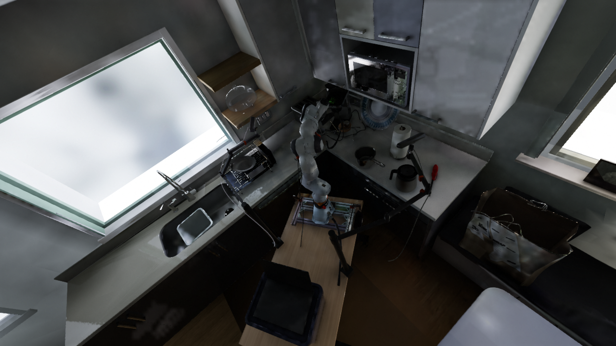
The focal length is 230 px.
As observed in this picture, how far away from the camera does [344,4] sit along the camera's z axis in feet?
4.416

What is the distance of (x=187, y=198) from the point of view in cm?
218.0

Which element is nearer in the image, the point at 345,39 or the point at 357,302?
the point at 345,39

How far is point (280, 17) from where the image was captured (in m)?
1.648

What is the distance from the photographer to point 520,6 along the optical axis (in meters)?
0.795

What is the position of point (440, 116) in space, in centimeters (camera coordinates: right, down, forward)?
(77.2, -33.2, 132.8)

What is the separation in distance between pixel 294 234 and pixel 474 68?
1.575 metres

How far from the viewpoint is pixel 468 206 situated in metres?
1.956

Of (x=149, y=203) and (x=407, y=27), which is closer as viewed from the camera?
(x=407, y=27)

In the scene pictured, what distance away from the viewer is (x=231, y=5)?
4.948 ft

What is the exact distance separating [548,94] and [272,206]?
79.20 inches

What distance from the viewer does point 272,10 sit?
159.3cm

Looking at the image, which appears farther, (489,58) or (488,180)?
(488,180)

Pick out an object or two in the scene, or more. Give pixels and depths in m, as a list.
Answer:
- paper bag [513,239]: 1.304 m
- cabinet door [285,73]: 1.897 m
- dark rectangular panel [288,288]: 1.403 m

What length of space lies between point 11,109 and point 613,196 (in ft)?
10.959

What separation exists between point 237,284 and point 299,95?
219.6 cm

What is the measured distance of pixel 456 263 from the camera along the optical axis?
202.5 cm

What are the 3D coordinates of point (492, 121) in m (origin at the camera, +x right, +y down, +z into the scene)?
(0.984, -0.273, 1.216)
